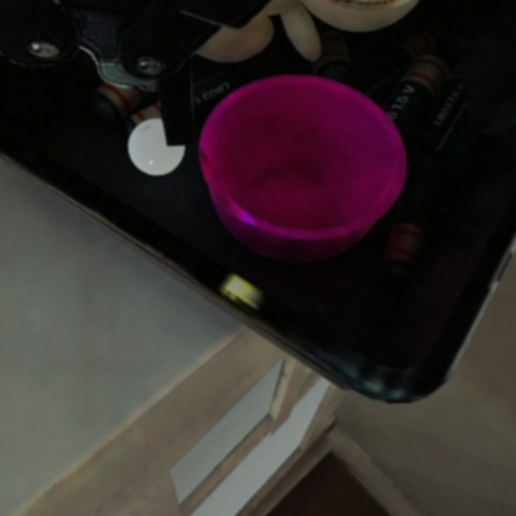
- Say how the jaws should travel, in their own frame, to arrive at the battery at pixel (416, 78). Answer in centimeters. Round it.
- Right 4 cm, up 4 cm, forward 5 cm.
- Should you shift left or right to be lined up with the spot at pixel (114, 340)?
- Left.
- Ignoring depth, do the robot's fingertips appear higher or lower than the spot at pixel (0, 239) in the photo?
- Higher.
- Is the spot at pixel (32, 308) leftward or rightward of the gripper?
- Left.
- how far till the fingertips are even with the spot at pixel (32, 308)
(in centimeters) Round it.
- 4 cm.
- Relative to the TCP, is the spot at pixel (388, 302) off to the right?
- Yes.
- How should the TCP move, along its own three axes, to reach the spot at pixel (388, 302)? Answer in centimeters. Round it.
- Right 2 cm, down 4 cm, forward 4 cm.
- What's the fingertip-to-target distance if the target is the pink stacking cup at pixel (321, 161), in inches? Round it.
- 2 in.
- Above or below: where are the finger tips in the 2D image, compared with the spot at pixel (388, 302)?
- Above.
